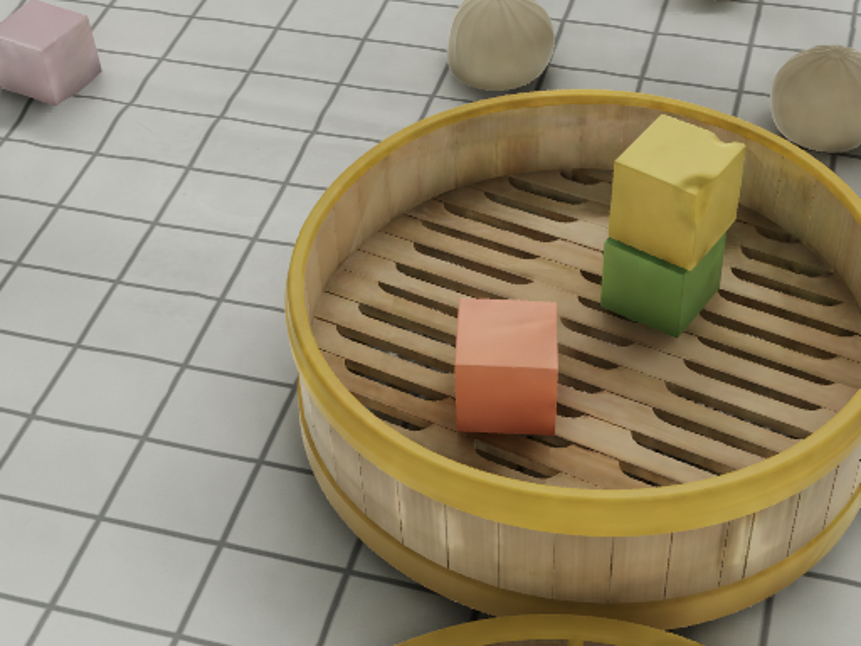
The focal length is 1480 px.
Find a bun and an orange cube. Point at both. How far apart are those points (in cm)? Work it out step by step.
Bun: pixel (480, 58), depth ≈ 70.3 cm
Orange cube: pixel (490, 352), depth ≈ 50.4 cm
Offset across the image ≈ 13.6 cm
Depth offset = 70.3 - 50.4 = 19.9 cm
Straight-line distance = sqrt(offset across the image^2 + depth offset^2) = sqrt(13.6^2 + 19.9^2) = 24.1 cm
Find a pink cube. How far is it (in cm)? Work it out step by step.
Location: (42, 39)
Opposite edges: (51, 5), (51, 103)
Size in the image = 103 - 5 = 98 px
True size ≈ 4.9 cm
Distance from the camera = focal length * true size / size in the image = 1480 * 4.9 / 98 = 74.0 cm
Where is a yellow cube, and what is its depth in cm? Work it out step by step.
Location: (670, 212)
Opposite edges: (650, 253), (698, 128)
Size in the image = sqrt((698 - 650)^2 + (253 - 128)^2) = 134 px
True size ≈ 4.8 cm
Distance from the camera = focal length * true size / size in the image = 1480 * 4.8 / 134 = 53.0 cm
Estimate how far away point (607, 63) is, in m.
0.73
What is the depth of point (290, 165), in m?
0.68
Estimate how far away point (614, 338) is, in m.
0.56
